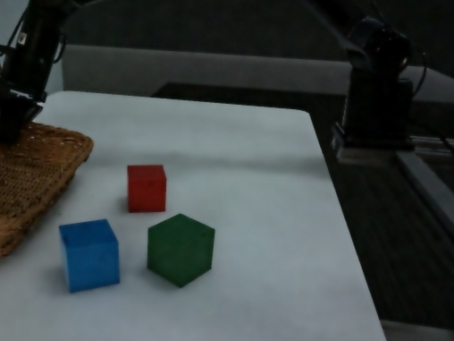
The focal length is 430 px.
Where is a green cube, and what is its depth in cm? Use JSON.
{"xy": [169, 258], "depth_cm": 42.8}
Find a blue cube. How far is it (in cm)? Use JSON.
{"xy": [86, 263], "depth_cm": 40.8}
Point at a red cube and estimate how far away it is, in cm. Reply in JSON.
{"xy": [139, 192], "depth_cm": 56.1}
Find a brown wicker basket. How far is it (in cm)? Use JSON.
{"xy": [4, 228], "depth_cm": 40.6}
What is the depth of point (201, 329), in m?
0.379
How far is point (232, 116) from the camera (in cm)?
105.2
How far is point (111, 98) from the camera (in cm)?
118.3
